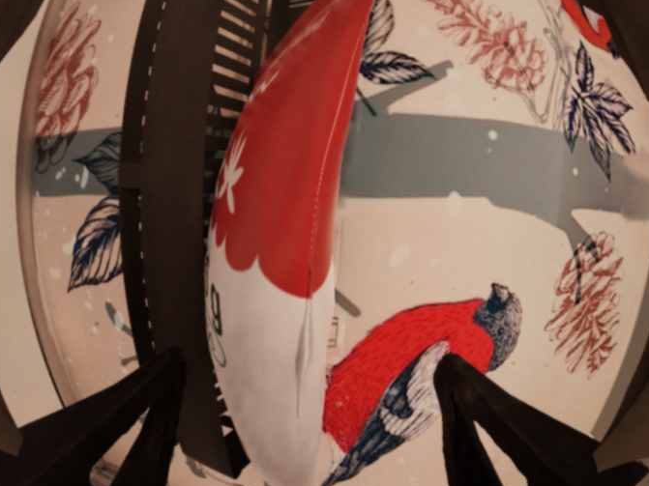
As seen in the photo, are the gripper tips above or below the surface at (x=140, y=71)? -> Below.
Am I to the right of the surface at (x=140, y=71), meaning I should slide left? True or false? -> True.
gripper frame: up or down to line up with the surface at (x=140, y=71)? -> Up.
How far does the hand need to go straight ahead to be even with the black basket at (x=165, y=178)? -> 5.1 cm.
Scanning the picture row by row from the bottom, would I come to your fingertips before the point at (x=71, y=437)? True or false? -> False.
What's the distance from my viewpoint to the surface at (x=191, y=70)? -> 11.0 cm.
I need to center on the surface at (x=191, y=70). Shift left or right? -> Left.
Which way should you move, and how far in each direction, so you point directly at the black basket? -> Left by 6.3 cm, then up by 5.5 cm.
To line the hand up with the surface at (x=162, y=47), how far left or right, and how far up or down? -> Left by 7.2 cm, then up by 11.6 cm.
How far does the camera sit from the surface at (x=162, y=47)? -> 11.5 cm.
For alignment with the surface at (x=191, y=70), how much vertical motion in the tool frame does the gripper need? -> Up by 10.1 cm.
